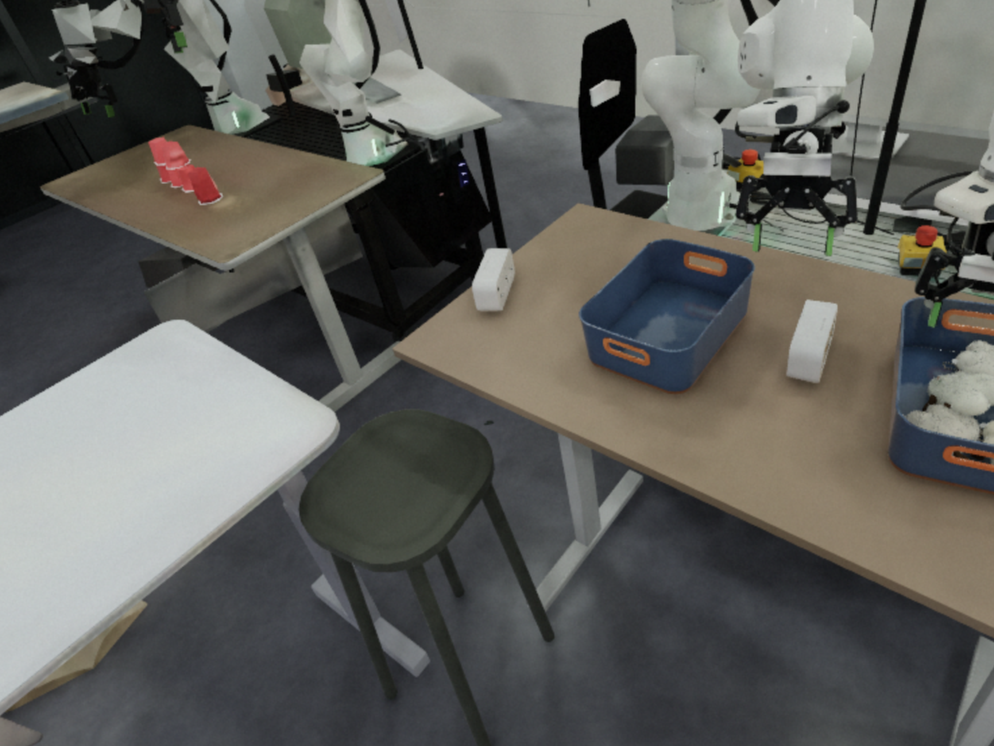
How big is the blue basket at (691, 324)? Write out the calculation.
Physical span ≈ 21.5 cm
Edge pixels: (619, 272), (720, 348)
Span in the image = √((720 − 619)² + (348 − 272)²) = 126 px
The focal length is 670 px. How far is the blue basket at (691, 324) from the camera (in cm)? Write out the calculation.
Depth = focal length × physical span / span in the image = 670 × 21.5 / 126 = 114.3 cm
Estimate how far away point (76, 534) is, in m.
0.983
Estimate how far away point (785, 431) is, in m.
0.944
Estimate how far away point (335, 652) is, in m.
1.692
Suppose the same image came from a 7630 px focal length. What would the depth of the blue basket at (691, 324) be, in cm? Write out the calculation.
Depth = focal length × physical span / span in the image = 7630 × 21.5 / 126 = 1301.9 cm
